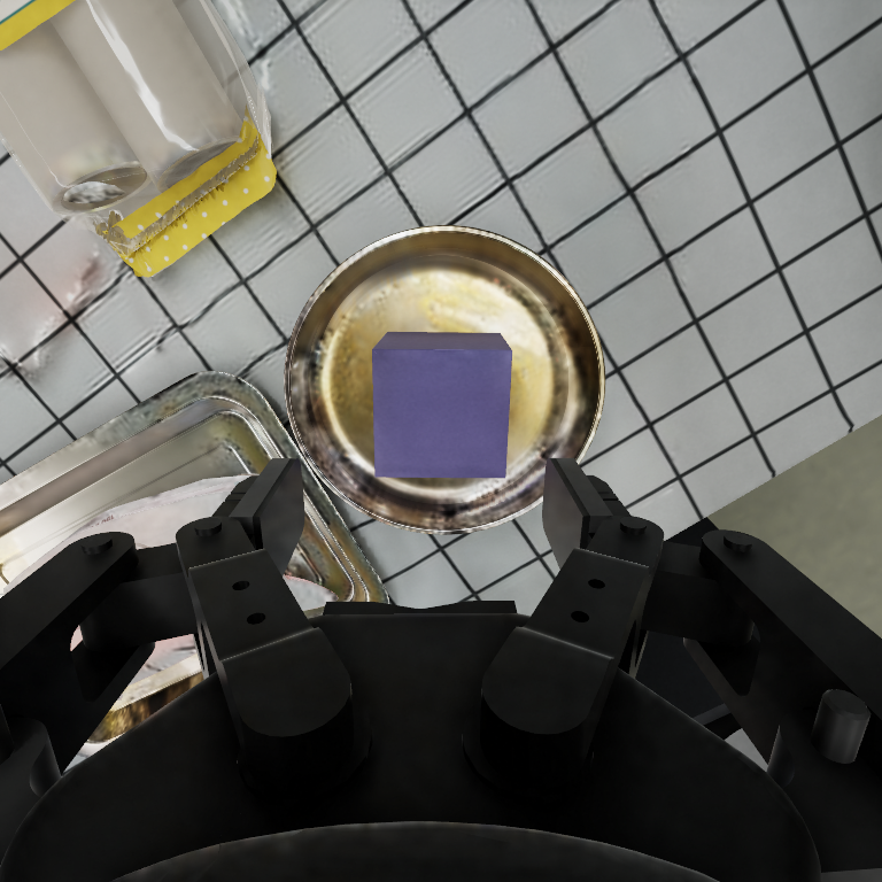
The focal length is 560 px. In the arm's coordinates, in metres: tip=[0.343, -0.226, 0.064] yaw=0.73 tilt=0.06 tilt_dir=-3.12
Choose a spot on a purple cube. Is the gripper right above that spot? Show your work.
Purple cube: at (467, 399)
Spot straight below the gripper: (432, 430)
Gap right in the image ~ 0.013 m
Gap up in the image ~ 0.012 m
Image right, in the arm's axes = (cos(yaw), sin(yaw)) = (cos(0.73), sin(0.73)) = (0.745, 0.667)
Image up, in the arm's axes = (-sin(yaw), cos(yaw)) = (-0.667, 0.745)
Move = gap right * image right + gap up * image up = 0.013 * (0.745, 0.667) + 0.012 * (-0.667, 0.745) = (0.002, 0.018) m
Goal = tip + move = (0.343, -0.226) + (0.002, 0.018) = (0.345, -0.208) m
Length of the move = sqrt(0.002**2 + 0.018**2) = 0.018 m
Lined up (within 0.02 m)? 0.018 < 0.02, so yes
